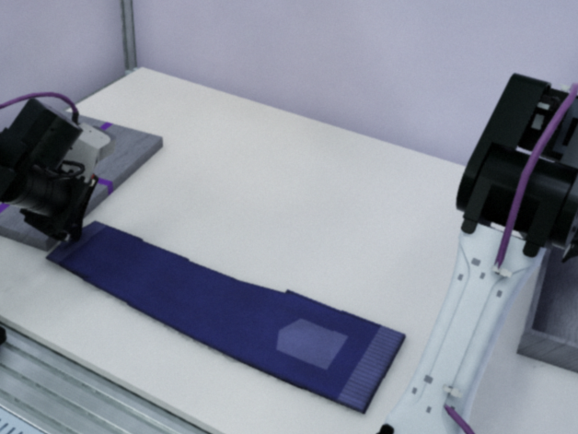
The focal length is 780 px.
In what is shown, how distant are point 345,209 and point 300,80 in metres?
0.340

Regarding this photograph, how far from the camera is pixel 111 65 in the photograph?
1.596 meters

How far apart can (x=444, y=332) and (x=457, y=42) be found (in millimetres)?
749

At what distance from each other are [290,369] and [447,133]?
0.606 m

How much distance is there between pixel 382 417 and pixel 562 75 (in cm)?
63.4

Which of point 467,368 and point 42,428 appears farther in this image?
point 42,428

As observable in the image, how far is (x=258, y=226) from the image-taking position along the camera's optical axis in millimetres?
1182

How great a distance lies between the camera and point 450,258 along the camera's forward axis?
114.8 cm

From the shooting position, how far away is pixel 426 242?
117.5 centimetres

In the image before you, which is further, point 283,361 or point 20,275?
point 20,275

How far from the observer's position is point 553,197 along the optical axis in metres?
0.614

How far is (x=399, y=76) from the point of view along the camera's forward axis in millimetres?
1359

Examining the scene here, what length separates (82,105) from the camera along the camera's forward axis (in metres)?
1.460

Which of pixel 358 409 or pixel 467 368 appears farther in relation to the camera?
pixel 358 409

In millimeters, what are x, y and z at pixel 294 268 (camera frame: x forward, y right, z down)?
(1105, 7, 73)

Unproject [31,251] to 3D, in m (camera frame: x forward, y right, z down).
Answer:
(1.097, -0.370, 0.049)

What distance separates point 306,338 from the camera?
0.979 meters
